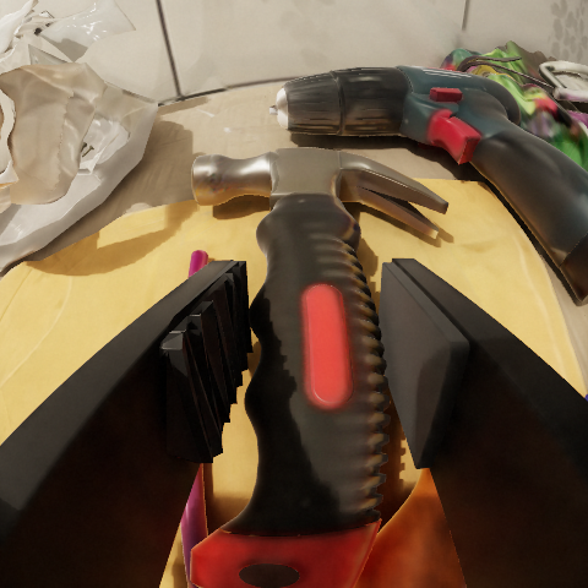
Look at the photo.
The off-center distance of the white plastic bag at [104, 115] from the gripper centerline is 7.7 inches left.
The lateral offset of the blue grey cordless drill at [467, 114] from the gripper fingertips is 3.5 inches right.
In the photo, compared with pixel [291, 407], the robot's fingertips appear higher.
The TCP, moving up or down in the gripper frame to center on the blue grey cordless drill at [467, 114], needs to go 3.3 inches up.
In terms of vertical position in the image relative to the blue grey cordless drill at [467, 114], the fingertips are further down.
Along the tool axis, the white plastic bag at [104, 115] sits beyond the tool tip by 6.7 inches.
